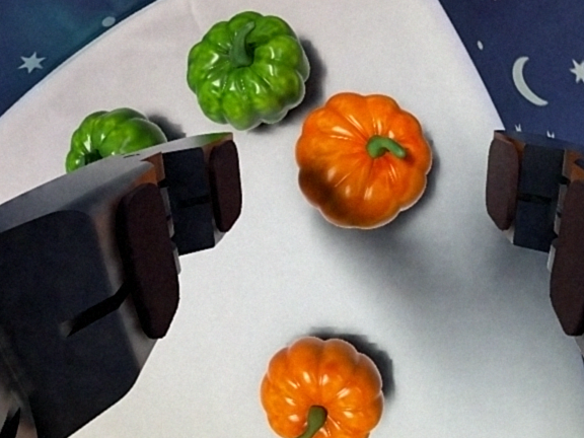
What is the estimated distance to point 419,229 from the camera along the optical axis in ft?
0.822

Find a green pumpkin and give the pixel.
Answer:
[235, 85]

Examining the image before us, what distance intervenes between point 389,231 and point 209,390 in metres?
0.184

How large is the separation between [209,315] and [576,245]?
0.255 metres

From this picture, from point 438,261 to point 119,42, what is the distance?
32.4 centimetres

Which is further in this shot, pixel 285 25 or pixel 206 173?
pixel 285 25

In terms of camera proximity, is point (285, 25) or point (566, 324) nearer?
point (566, 324)

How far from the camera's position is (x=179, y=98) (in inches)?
11.16

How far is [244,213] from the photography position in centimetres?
27.2

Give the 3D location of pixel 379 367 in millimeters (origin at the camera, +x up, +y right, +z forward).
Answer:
(-106, 60, 253)

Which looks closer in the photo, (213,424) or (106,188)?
(106,188)

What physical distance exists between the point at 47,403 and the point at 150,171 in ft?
0.168

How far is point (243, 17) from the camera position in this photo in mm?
220

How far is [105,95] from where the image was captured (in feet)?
0.974

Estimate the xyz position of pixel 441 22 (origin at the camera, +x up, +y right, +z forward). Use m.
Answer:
(0.154, 0.108, 0.252)

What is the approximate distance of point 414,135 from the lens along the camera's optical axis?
0.203 meters

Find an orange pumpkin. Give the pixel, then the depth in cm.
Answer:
(375, 142), 19.6 cm

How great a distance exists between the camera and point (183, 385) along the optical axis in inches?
10.97

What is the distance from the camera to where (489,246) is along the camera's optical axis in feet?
0.792
